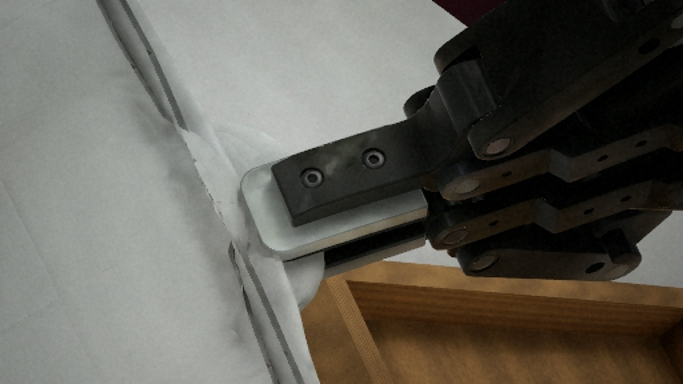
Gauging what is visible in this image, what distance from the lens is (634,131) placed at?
51.2cm

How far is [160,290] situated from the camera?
1.672 feet

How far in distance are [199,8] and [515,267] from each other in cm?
20.6

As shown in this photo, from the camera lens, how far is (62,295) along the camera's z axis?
51.3 cm

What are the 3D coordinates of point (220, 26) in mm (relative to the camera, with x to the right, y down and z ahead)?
(-37, -51, 732)

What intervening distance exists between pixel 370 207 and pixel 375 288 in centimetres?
14.6

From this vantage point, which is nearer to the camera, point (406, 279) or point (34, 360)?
point (34, 360)

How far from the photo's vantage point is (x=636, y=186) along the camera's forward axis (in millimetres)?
535

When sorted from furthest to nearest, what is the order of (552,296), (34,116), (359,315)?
(552,296), (359,315), (34,116)

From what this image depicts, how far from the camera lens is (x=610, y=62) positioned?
1.589ft

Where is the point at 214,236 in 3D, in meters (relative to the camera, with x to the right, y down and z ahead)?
(-0.027, 0.010, 0.514)

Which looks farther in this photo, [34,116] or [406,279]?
[406,279]

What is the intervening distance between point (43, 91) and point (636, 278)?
0.325 metres

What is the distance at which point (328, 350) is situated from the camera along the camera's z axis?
0.636m

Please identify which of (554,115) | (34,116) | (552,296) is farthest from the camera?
(552,296)

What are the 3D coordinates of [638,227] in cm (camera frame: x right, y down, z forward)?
(7.1, 0.8, 57.3)

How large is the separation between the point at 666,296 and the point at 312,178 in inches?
10.74

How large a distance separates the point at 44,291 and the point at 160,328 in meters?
0.028

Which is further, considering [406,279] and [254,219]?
[406,279]

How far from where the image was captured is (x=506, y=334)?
2.346 ft

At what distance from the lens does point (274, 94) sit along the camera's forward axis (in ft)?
2.389

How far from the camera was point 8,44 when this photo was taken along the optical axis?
1.756ft

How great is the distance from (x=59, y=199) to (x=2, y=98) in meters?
0.029
